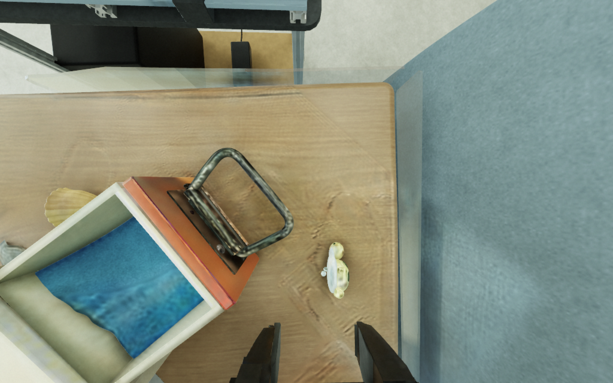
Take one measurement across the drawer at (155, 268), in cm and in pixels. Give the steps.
Real span ≈ 11.1 cm
Edge pixels: (100, 194), (200, 328)
Span in pixels = √((200 − 100)² + (328 − 194)²) = 167 px
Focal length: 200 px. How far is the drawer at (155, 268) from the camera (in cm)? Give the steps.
Depth = focal length × real span / span in pixels = 200 × 11.1 / 167 = 13.3 cm
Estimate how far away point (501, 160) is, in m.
0.194
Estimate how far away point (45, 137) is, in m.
0.207
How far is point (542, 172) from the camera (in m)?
0.171
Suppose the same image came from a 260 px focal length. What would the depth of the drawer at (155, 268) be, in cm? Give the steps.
Depth = focal length × real span / span in pixels = 260 × 11.1 / 167 = 17.3 cm
